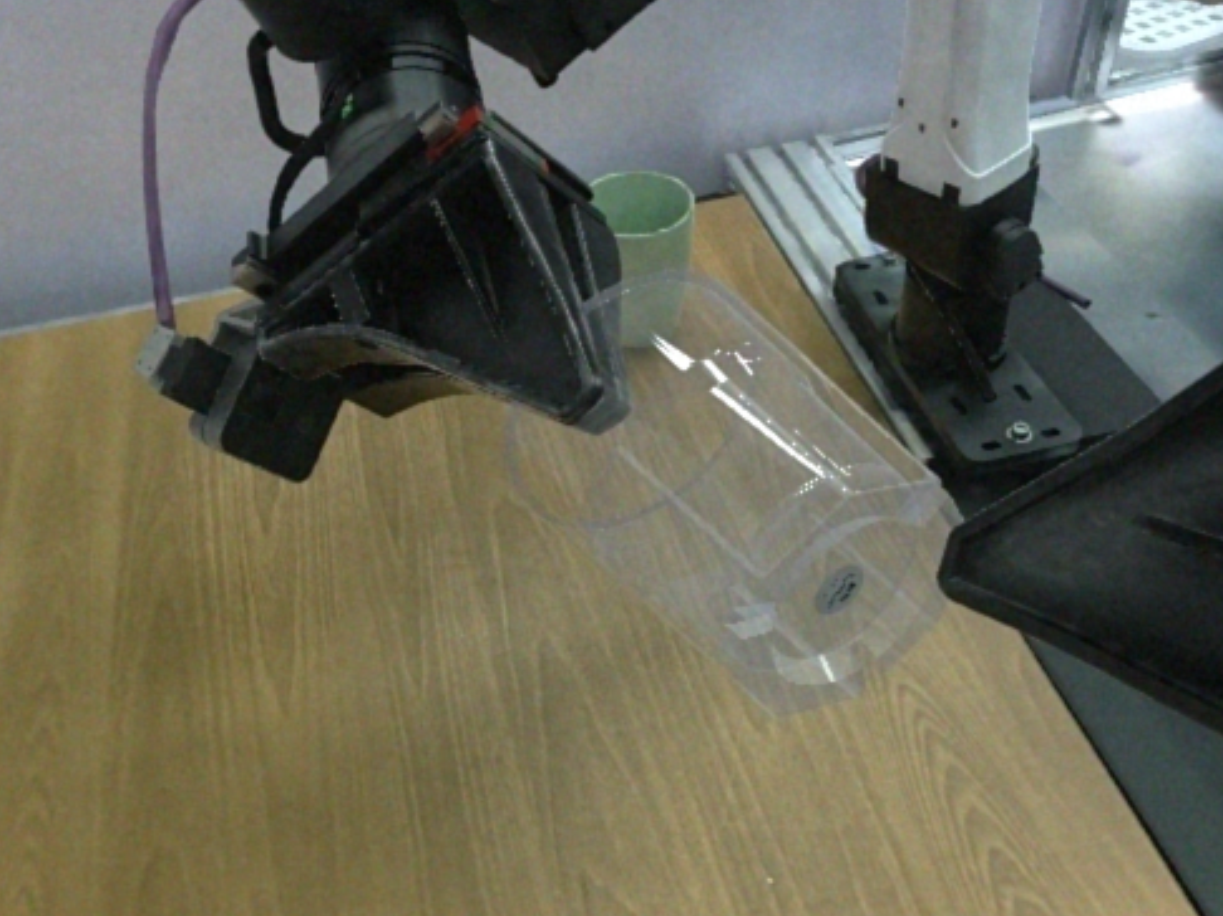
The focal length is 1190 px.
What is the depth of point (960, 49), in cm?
58.3
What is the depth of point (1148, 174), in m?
0.910
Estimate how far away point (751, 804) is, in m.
0.568
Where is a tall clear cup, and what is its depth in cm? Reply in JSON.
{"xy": [753, 549], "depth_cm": 24.9}
